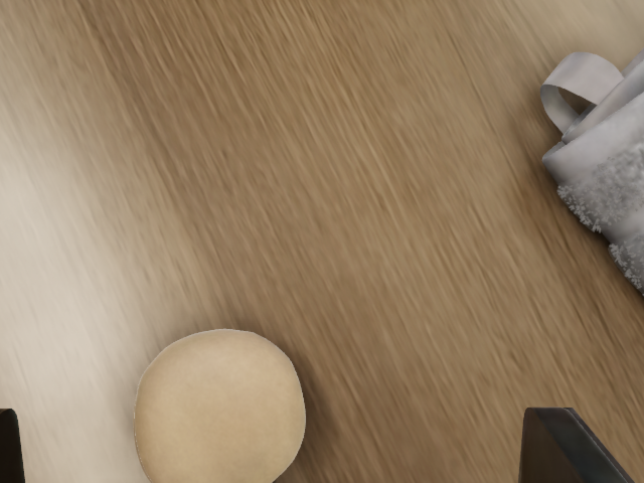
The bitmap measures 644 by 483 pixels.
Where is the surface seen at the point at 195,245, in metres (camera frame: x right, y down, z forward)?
(-0.044, 0.001, 0.219)

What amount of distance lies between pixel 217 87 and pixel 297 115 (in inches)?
1.23

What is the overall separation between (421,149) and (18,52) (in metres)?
0.153

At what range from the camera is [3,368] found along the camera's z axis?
0.680 ft

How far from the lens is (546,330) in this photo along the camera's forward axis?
0.220 meters

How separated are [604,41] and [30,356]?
9.44 inches

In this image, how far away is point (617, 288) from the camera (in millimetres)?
224

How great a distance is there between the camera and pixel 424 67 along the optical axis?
0.774 ft

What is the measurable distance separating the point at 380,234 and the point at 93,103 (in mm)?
115

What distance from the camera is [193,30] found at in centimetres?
23.4

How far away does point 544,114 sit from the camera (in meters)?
0.235

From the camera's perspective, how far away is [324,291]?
218 millimetres

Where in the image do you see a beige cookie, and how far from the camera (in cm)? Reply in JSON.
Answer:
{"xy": [246, 416], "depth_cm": 17.9}

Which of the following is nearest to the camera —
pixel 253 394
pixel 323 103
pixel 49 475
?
pixel 253 394

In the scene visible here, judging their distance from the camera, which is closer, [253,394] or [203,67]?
[253,394]

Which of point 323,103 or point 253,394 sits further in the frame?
point 323,103

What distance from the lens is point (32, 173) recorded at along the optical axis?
22.0cm

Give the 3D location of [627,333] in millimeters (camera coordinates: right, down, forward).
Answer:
(107, 32, 221)
